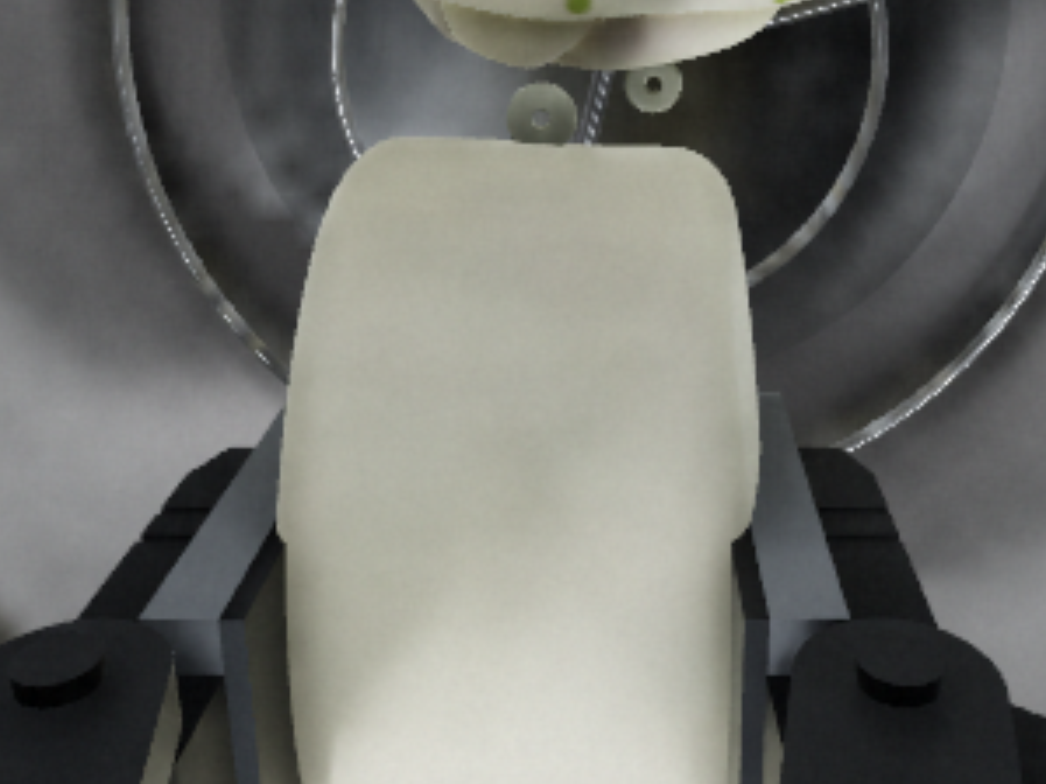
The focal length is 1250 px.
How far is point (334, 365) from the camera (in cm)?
8.7
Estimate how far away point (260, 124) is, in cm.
17.1
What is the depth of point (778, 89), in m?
0.168
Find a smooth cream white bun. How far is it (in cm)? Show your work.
Pixel: (568, 432)
Endpoints: (279, 484), (754, 484)
Span in pixels = 754 - 279 = 475 px
True span ≈ 3.3 cm
Distance from the camera = focal length · true span / span in pixels = 1250 · 3.3 / 475 = 8.7 cm
